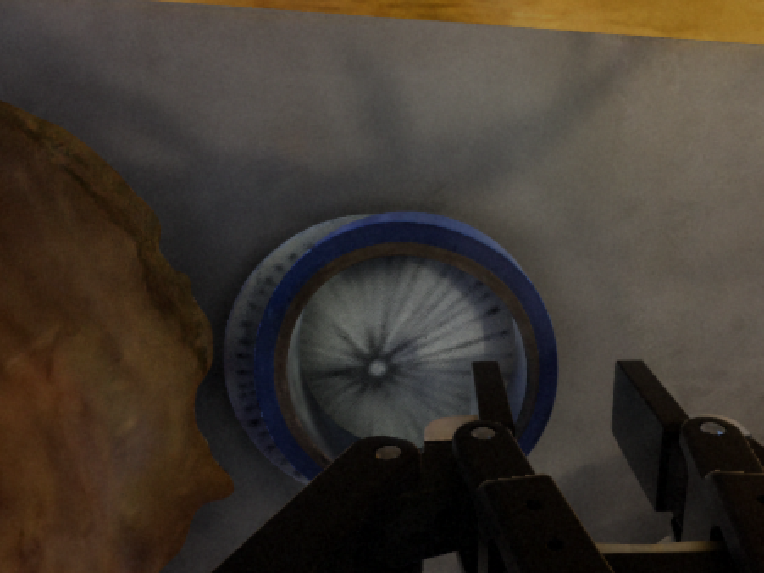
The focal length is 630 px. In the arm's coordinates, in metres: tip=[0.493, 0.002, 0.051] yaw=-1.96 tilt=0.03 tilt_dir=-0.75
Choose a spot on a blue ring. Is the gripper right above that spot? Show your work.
Blue ring: pixel (468, 246)
Going straight down, the gripper lands at: (539, 361)
Offset right in the image ≈ -0.021 m
Offset up in the image ≈ 0.036 m
Image right, in the arm's axes = (cos(yaw), sin(yaw)) = (cos(-1.96), sin(-1.96)) = (-0.379, -0.925)
Image up, in the arm's axes = (-sin(yaw), cos(yaw)) = (0.925, -0.379)
Move = offset right * image right + offset up * image up = -0.021 * (-0.379, -0.925) + 0.036 * (0.925, -0.379) = (0.041, 0.006) m
Target = tip + move = (0.493, 0.002) + (0.041, 0.006) = (0.534, 0.008) m
Distance to move = sqrt(0.041^2 + 0.006^2) = 0.041 m
Lined up (within 0.02 m)? 0.041 >= 0.02, so no
